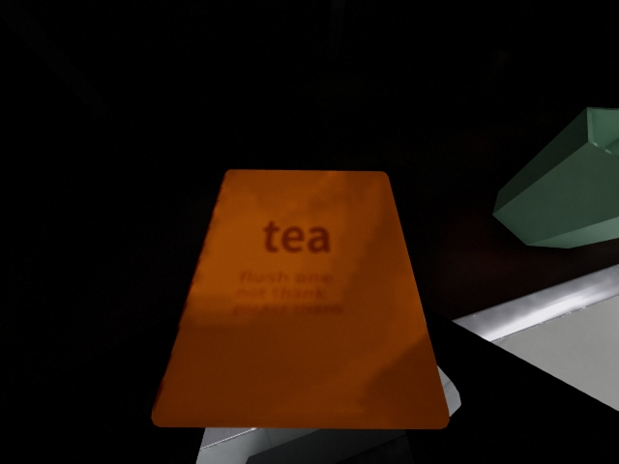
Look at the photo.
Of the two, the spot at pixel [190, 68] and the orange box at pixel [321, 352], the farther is the spot at pixel [190, 68].
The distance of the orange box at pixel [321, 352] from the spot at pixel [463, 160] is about 27 cm.
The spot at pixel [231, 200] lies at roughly 8 cm from the camera.
